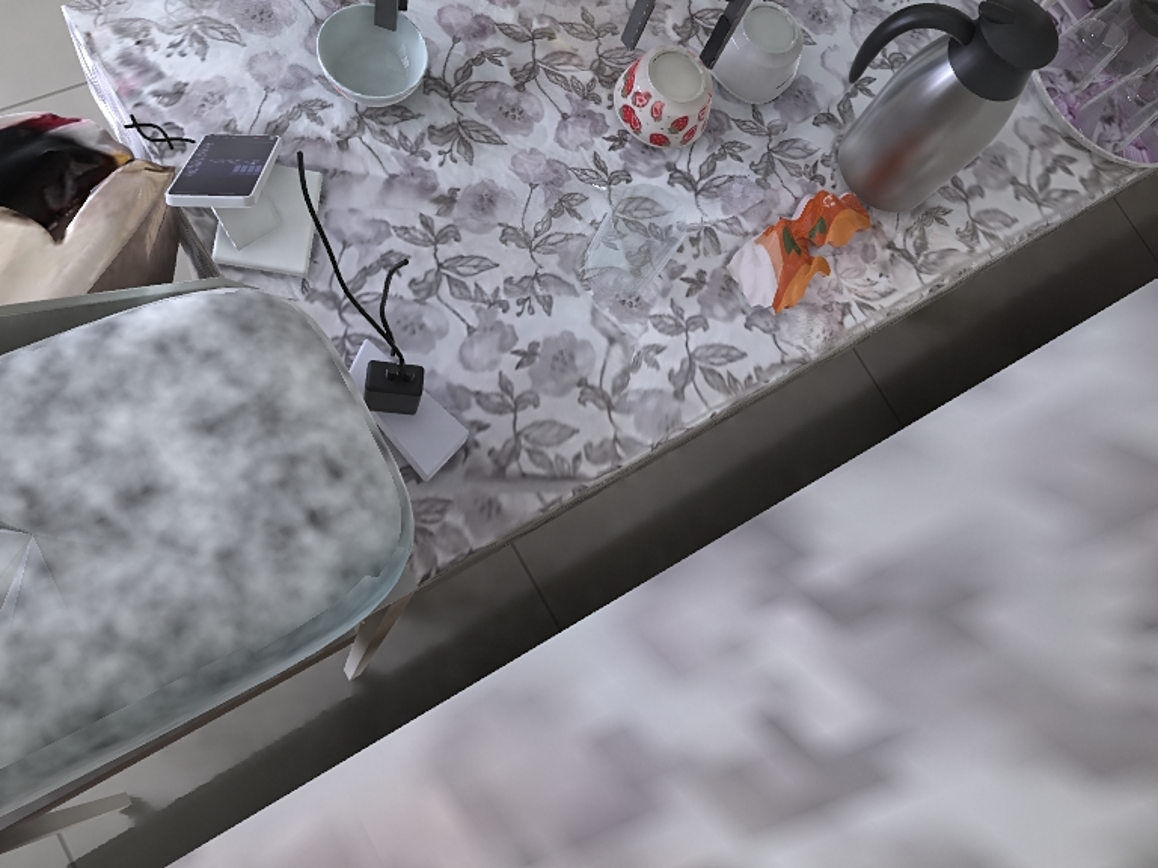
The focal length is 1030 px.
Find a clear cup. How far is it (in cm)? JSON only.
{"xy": [632, 264], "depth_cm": 104.0}
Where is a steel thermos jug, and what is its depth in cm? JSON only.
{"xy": [894, 155], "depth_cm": 114.8}
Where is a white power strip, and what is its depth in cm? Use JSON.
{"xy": [418, 440], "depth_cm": 99.9}
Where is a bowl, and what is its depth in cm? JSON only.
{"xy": [373, 50], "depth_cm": 112.5}
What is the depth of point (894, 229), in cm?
123.8
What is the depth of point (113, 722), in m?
0.51
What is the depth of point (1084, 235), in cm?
227.4
